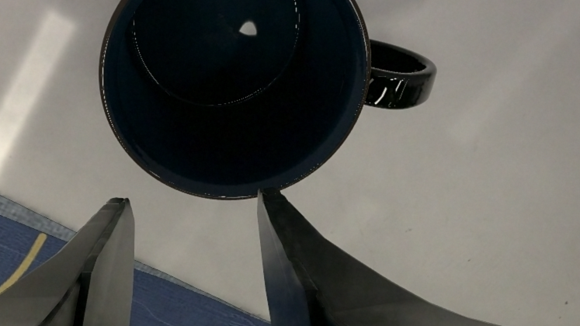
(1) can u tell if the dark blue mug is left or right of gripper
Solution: Right.
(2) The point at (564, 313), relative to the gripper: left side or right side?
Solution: Right.
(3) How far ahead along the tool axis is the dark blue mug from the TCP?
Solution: ~107 mm.
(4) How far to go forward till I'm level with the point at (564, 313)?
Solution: ~41 mm.
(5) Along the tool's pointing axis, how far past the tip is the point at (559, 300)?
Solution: ~46 mm.
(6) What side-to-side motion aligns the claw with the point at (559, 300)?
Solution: 236 mm right.
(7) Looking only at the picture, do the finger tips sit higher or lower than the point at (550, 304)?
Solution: Higher.
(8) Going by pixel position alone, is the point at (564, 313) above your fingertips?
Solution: No.
